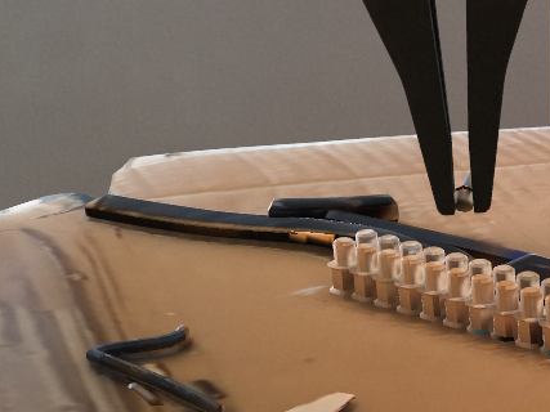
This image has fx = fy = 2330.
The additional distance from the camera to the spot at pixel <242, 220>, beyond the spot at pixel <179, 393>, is thirteen centimetres.
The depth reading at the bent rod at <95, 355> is sixty-four centimetres.
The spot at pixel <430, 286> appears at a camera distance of sixty-eight centimetres.
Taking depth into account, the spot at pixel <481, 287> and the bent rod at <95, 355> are eleven centimetres apart.
